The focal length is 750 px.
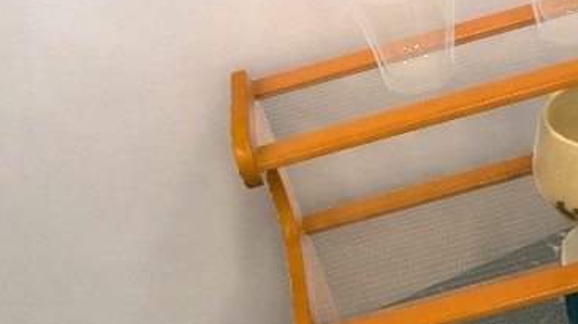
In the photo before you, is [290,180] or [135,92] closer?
[135,92]

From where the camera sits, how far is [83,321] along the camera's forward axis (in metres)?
0.652

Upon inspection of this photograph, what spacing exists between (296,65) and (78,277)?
0.249 meters

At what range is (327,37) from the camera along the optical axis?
0.563 m

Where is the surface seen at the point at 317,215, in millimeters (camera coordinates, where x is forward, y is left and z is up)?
(622, -24, -45)

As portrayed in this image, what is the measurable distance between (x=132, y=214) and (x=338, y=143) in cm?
21.9

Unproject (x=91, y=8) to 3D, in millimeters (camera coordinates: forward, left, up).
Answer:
(510, 131, 103)

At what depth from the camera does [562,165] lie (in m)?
0.484

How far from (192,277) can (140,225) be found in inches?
2.92

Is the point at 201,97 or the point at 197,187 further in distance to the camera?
the point at 197,187

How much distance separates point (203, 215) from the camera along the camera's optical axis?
624 mm

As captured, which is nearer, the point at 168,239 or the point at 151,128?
the point at 151,128

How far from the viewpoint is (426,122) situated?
454 millimetres

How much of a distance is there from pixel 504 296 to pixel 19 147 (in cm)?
35.7

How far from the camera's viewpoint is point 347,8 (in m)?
0.555

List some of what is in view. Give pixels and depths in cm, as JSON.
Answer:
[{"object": "clear glass", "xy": [422, 56], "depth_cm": 45.7}]

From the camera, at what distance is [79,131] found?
1.826ft

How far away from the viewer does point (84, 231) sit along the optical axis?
0.604 metres
